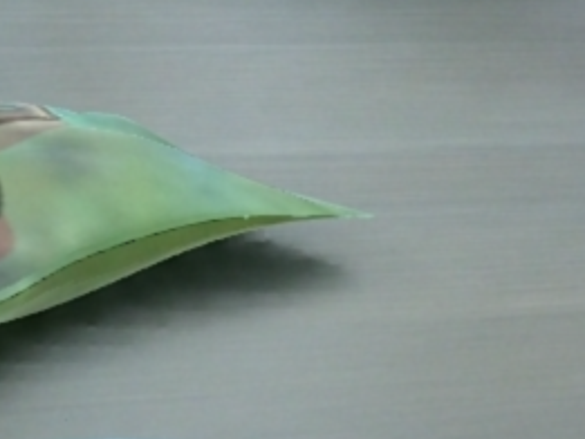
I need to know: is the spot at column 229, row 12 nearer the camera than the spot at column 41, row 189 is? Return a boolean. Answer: false
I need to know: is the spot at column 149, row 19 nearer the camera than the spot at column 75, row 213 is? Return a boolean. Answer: false
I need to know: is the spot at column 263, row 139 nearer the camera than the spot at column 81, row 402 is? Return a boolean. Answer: false
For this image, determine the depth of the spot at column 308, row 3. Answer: 51.2 cm.
